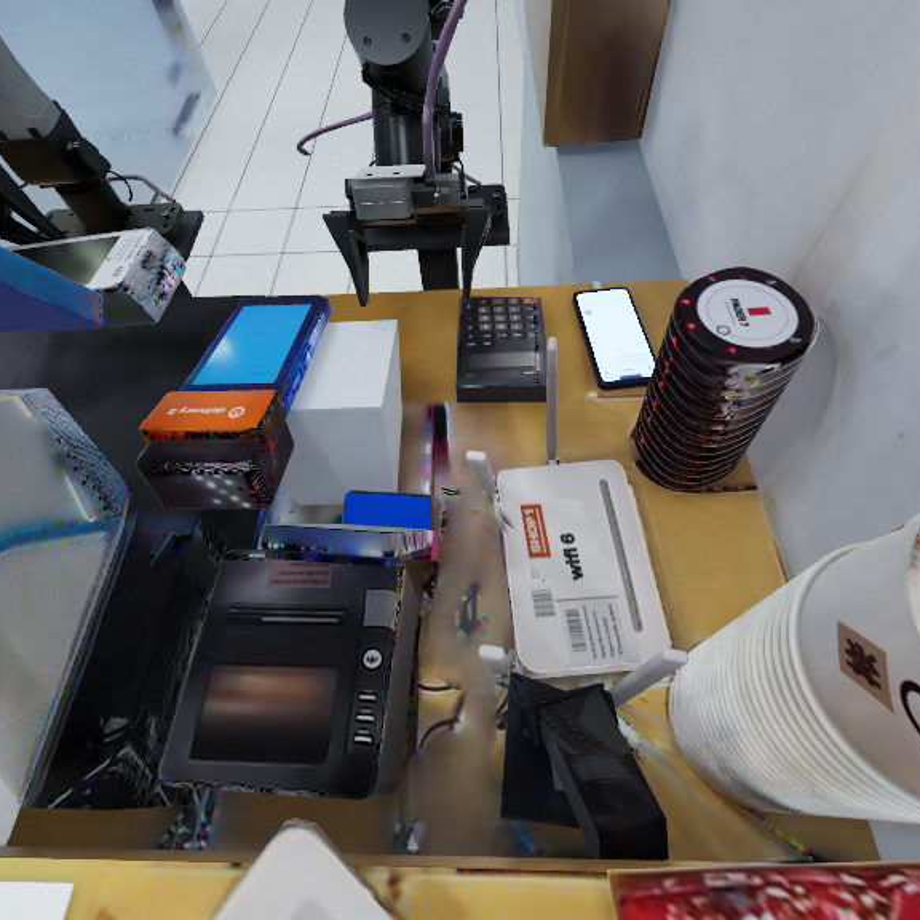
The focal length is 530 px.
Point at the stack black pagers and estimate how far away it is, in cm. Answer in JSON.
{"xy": [721, 307], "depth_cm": 40.6}
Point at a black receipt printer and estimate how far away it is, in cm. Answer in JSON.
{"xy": [307, 638], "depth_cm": 36.7}
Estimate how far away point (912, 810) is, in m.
0.223
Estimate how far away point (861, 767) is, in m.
0.225
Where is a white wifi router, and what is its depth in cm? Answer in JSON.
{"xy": [564, 585], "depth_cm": 45.9}
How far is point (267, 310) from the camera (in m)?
0.471
